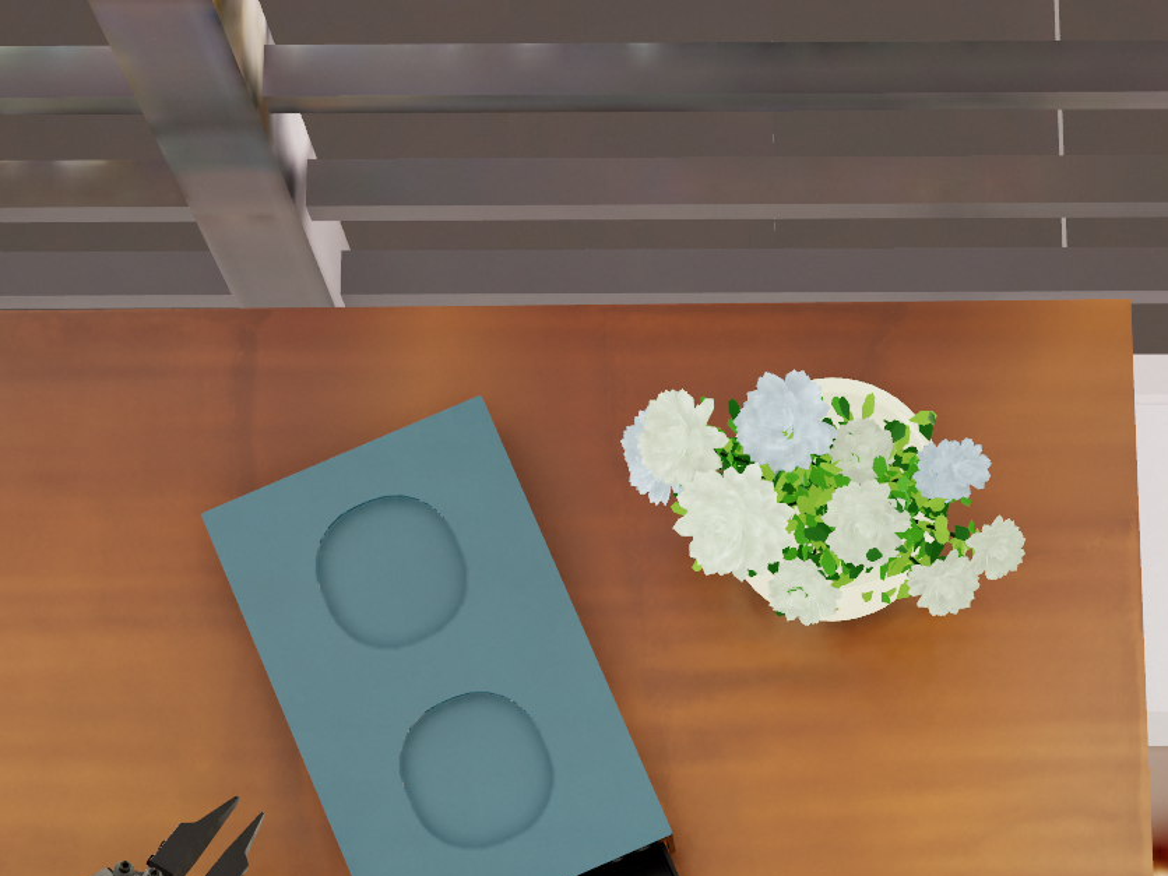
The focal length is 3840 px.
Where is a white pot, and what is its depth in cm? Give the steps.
Position in the image: (798, 461)
Endpoints: (814, 380), (832, 621)
Span in pixels = √((832 − 814)² + (621 − 380)²) = 242 px
Physical span ≈ 11.6 cm
Depth = focal length × physical span / span in pixels = 3840 × 11.6 / 242 = 184.1 cm
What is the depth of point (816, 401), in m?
1.781
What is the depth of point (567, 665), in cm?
184.6
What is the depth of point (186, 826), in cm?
176.7
